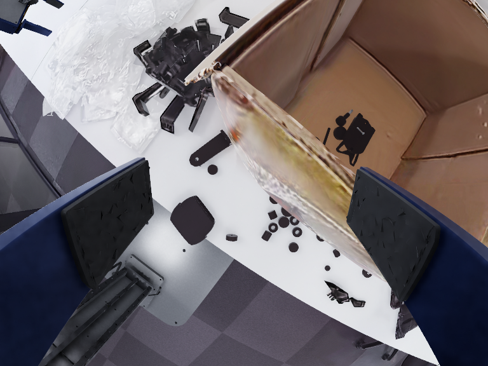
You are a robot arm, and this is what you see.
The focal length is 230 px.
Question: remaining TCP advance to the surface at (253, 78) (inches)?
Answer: ~4.7 in

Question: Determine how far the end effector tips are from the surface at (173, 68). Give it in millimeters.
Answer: ~414 mm

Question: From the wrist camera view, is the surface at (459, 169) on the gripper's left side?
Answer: no

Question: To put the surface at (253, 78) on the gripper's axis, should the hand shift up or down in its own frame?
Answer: up

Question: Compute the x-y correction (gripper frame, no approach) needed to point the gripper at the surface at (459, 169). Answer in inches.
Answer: right by 12.7 in; down by 1.0 in

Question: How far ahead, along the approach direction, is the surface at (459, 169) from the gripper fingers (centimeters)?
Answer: ~15.5 cm

